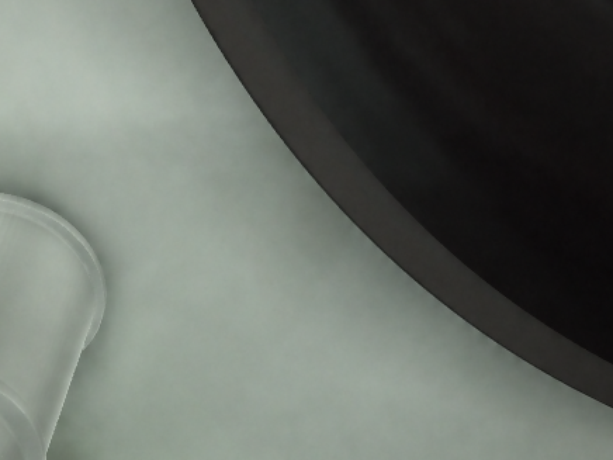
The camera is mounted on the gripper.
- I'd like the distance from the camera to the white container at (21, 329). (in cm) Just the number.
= 18.9
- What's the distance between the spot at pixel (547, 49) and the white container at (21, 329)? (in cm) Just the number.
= 10.6
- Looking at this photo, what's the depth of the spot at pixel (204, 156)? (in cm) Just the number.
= 21.0
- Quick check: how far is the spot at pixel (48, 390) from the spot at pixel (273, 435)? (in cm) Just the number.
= 7.4
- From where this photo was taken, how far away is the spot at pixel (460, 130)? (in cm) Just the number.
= 17.5
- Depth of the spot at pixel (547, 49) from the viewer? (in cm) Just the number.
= 19.1
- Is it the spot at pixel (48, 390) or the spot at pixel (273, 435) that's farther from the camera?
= spot at pixel (273, 435)
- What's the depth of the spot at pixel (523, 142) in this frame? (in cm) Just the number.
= 18.6
